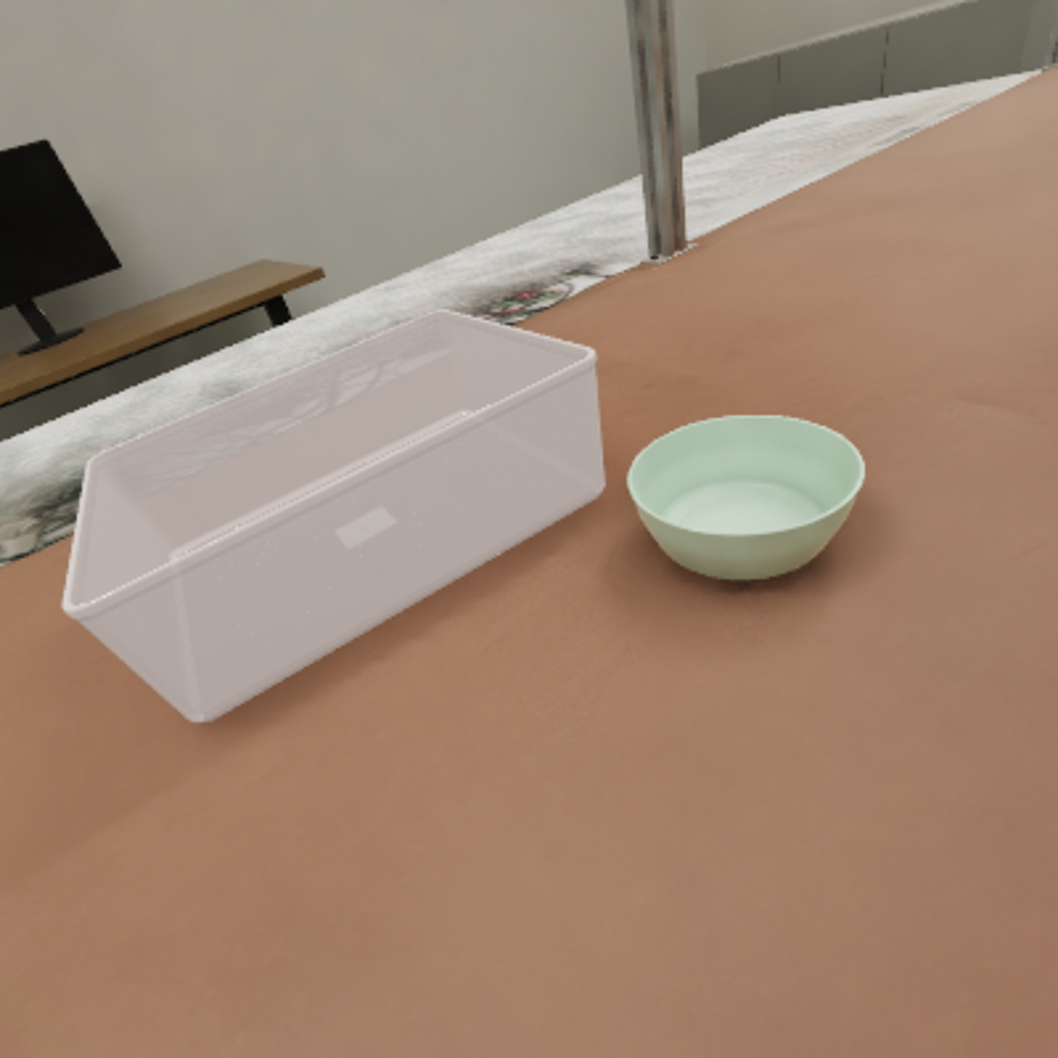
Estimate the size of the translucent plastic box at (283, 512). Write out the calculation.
Physical size ≈ 32.2 cm
Edge pixels: (85, 626), (579, 344)
Size in pixels = √((579 − 85)² + (626 − 344)²) = 569 px
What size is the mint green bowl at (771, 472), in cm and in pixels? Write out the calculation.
Physical size ≈ 11.4 cm
Edge pixels: (632, 497), (856, 497)
Size in pixels = 856 − 632 = 224 px
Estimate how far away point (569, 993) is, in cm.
19.6
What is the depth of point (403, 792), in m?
0.27
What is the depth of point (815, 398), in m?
0.45
